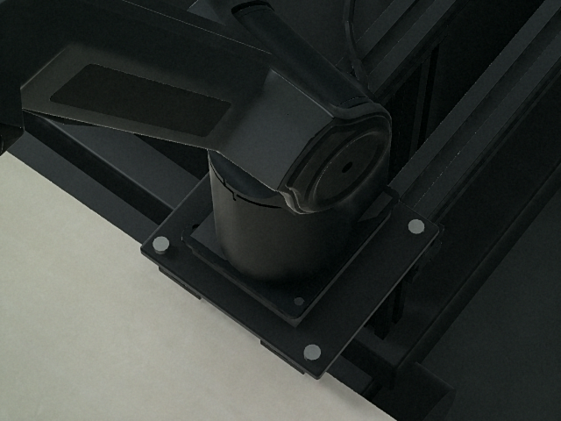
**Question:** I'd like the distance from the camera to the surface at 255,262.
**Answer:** 80.4 centimeters

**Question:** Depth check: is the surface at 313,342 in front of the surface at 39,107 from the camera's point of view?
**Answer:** no

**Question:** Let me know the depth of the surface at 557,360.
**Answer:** 165.0 centimeters

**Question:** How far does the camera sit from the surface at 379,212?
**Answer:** 84.1 centimeters

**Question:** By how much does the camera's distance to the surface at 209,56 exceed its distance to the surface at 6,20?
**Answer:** 11.7 centimeters

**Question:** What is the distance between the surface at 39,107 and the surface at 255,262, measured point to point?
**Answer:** 26.9 centimeters

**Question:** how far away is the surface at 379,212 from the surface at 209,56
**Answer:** 24.2 centimeters

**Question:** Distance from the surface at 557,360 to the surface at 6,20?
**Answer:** 122.6 centimeters

